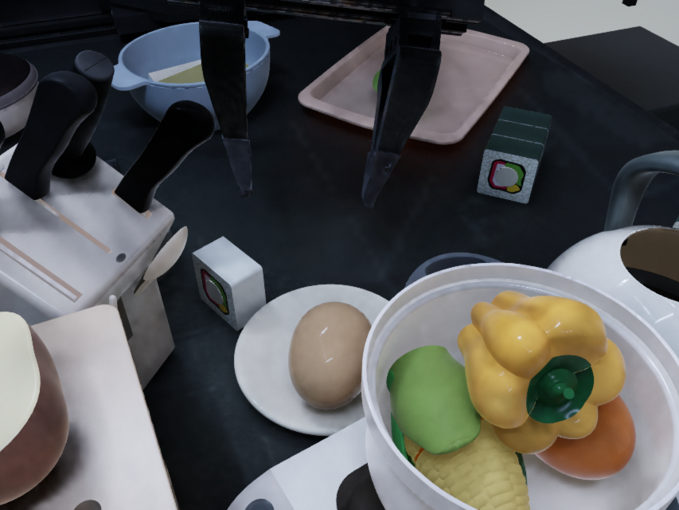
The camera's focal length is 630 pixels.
Which sits further from the lens, the point at (x=196, y=267) or the toy vegetable at (x=516, y=355)?
point at (x=196, y=267)
Relative to the camera, is the brown oval toy at (x=338, y=324) farther off than the toy knife at (x=183, y=120)?
yes
Distance from the point at (x=196, y=267) to the brown oval toy at (x=338, y=324), in centimetres?
10
Say how far the point at (x=411, y=381) is from the toy vegetable at (x=516, y=355). I need it in centimetres.
5
Let me know the depth of the point at (x=560, y=148). I need it in centimetres.
50
What distance is the point at (x=411, y=381) from the camera at, in centimetres?
23
distance from camera to the point at (x=220, y=343), in centimetres?
35
Please give distance of the toy knife at (x=183, y=120) from the point at (x=68, y=463). I need it in centimetres.
12
